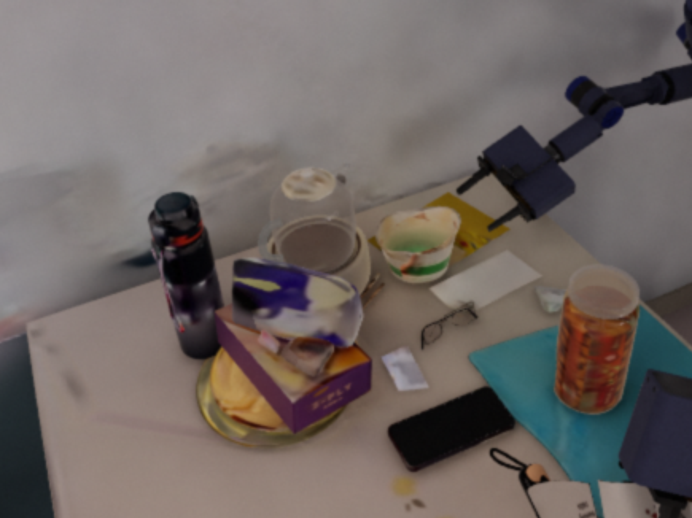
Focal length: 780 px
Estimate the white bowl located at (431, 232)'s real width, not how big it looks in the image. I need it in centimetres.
about 13.4 cm

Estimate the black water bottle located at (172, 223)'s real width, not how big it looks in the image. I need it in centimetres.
about 7.9 cm

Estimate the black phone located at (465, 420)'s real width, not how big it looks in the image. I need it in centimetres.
about 7.7 cm

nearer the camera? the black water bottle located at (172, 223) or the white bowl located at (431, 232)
the black water bottle

